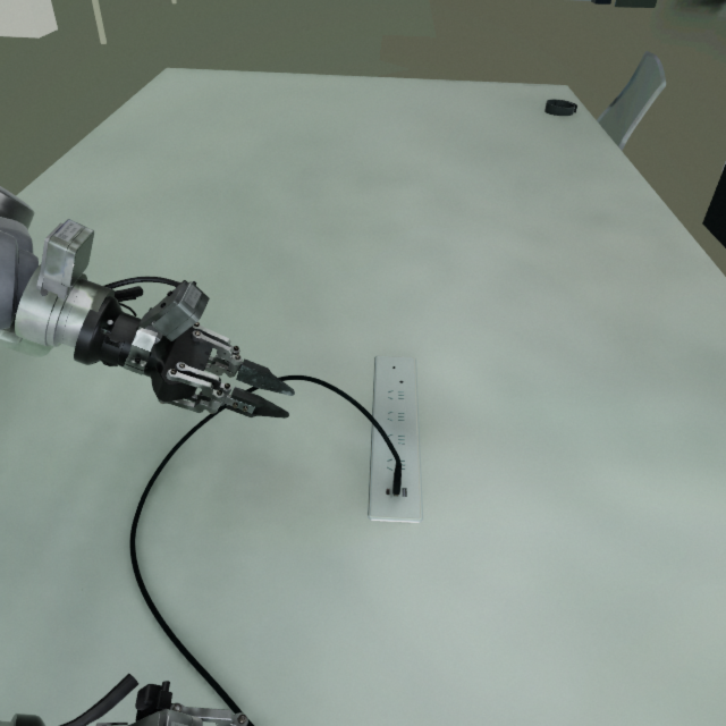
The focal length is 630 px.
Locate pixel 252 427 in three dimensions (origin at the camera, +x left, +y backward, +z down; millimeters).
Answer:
(140, -791, 81)

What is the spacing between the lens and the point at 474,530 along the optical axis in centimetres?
67.5

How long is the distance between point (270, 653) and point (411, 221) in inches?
36.07

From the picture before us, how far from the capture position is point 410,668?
1.823 ft

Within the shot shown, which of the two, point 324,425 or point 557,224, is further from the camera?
point 557,224

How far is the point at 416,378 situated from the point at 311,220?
531 millimetres

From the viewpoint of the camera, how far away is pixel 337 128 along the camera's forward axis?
67.87 inches

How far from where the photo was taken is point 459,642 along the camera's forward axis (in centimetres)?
57.6

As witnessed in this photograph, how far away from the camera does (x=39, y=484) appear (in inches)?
27.90

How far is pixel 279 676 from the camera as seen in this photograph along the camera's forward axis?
1.795ft

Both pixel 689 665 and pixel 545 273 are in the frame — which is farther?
pixel 545 273

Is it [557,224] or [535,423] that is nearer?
[535,423]

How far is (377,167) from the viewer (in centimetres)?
150.5

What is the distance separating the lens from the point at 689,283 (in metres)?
1.107

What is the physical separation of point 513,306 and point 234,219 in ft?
1.937

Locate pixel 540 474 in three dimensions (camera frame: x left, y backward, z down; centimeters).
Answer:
(-21.0, -74.1, 13.2)
